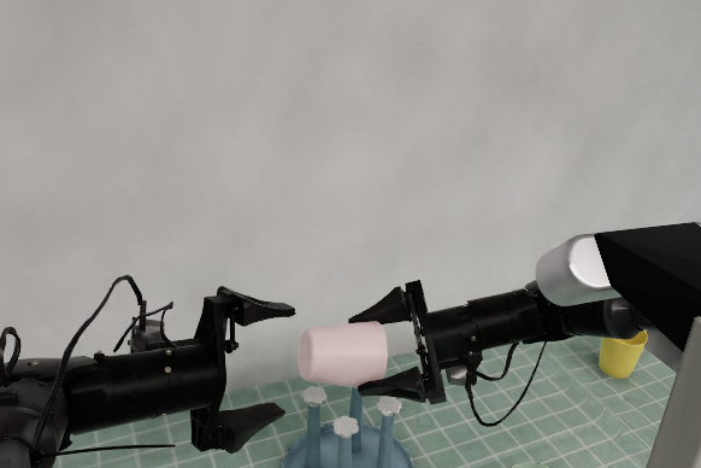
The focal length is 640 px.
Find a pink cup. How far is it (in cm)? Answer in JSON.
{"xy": [322, 360], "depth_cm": 66.9}
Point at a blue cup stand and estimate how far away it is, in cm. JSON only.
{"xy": [333, 466], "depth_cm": 89.2}
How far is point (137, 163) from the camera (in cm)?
79.7
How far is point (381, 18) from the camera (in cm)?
84.8
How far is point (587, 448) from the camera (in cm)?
96.9
